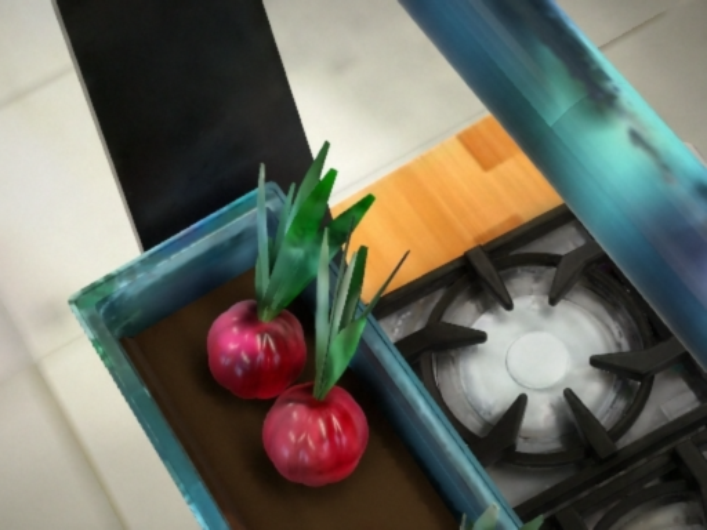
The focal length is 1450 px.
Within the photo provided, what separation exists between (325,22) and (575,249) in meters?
0.892

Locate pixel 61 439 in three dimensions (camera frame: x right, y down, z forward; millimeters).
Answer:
(-279, 167, 1380)

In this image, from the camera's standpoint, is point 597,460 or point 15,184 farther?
point 15,184

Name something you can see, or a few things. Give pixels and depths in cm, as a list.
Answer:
- red round vegetable (315, 417): 55.7 cm

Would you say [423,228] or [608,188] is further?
[423,228]

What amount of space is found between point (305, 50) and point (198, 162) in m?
0.990

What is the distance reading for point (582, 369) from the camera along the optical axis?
72.0 cm

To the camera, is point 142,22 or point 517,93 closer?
point 517,93

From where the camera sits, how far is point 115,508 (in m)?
1.342

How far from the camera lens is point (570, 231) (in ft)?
2.510

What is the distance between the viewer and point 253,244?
2.061 ft

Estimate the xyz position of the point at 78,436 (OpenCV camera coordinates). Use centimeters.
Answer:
(-26.3, 16.4, 137.9)

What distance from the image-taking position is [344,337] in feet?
1.738

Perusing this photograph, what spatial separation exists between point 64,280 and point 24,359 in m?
0.091

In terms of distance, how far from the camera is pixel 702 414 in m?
0.696

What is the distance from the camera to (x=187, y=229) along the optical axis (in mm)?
607

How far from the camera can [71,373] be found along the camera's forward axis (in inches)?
55.56

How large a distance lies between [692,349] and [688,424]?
0.503 meters
